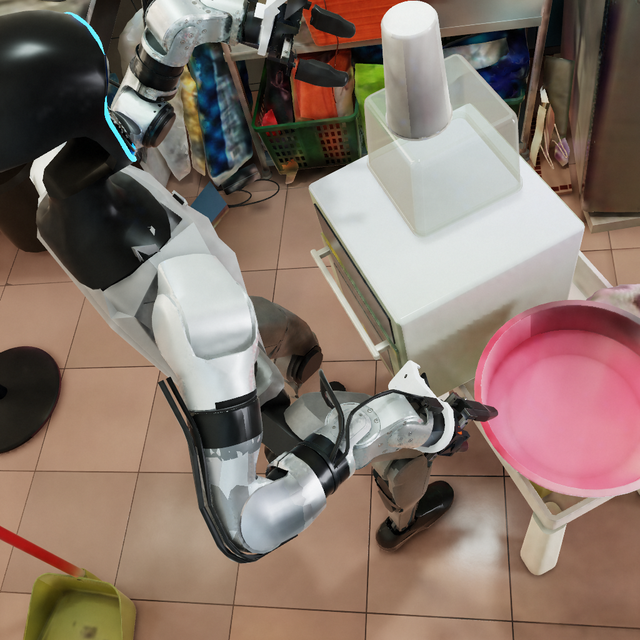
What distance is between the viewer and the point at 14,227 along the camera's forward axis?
2.053 metres

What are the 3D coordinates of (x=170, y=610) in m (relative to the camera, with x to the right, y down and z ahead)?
(-0.339, 0.659, 1.532)

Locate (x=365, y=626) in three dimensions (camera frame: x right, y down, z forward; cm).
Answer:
(9.7, 64.7, 142.9)

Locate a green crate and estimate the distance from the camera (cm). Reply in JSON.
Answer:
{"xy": [287, 144], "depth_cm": 192.2}

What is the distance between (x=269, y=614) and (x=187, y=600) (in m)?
0.196

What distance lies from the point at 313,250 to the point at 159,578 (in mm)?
910

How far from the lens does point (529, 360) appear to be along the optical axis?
1044 millimetres

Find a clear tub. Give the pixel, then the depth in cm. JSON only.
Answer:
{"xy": [473, 179], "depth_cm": 92.5}

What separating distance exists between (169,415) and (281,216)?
2.234ft

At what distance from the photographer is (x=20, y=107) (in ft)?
1.548

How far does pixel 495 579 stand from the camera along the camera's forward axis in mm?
1419

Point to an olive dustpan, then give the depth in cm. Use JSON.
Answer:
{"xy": [75, 603], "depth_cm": 158.6}

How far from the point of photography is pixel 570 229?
0.937 m

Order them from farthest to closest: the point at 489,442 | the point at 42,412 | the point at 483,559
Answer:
1. the point at 42,412
2. the point at 483,559
3. the point at 489,442

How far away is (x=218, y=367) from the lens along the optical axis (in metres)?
0.571

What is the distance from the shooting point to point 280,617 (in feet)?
4.837

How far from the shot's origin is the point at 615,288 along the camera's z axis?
1.160m

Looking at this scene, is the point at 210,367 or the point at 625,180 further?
the point at 625,180

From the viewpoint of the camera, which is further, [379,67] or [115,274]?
[379,67]

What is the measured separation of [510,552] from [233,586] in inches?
24.28

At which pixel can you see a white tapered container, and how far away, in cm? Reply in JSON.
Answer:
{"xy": [417, 104], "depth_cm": 83.3}
